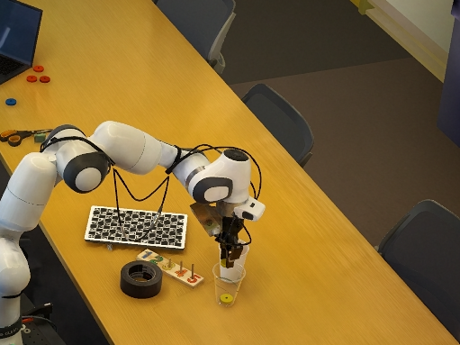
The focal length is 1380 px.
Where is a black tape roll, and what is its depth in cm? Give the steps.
Position in the image: (126, 275)
Endpoints: (119, 279), (162, 279)
Apparent size = 162 - 119 = 43 px
Actual size ≈ 12.1 cm
Distance = focal length × actual size / apparent size = 1380 × 12.1 / 43 = 388.3 cm
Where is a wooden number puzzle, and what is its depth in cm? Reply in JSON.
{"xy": [182, 275], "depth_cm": 400.8}
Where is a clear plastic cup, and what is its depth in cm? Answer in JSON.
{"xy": [235, 276], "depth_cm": 392.4}
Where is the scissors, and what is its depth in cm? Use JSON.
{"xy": [24, 134], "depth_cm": 458.2}
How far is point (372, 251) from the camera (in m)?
4.187
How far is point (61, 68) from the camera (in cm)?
498.8
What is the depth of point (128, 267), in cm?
395.8
